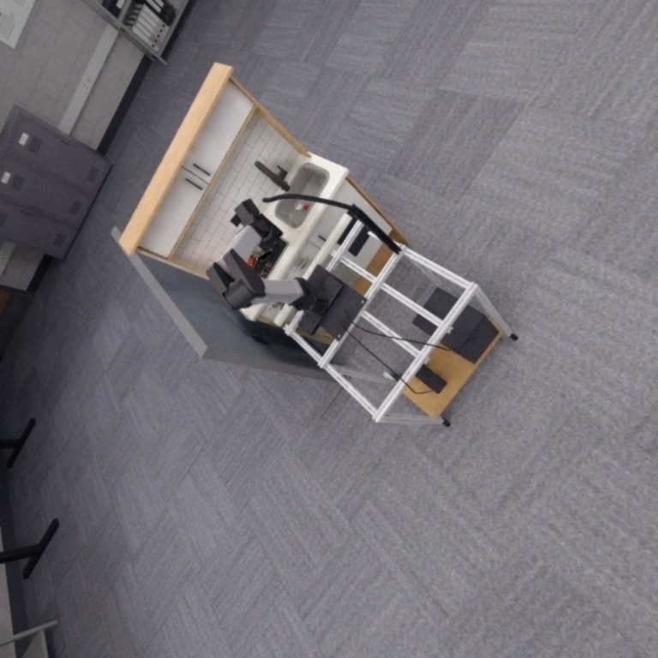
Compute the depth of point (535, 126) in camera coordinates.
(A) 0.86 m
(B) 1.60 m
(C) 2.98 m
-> B
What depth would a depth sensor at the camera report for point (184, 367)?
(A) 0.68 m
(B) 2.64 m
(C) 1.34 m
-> B
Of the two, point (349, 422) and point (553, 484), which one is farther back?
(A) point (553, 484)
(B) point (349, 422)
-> B
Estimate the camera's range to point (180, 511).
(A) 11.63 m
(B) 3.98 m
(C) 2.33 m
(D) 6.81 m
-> C
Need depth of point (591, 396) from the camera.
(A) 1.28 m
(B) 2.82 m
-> A
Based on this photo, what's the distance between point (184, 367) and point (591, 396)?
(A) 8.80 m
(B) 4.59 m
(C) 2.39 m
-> C
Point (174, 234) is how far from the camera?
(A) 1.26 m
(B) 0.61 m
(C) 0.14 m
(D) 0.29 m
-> A
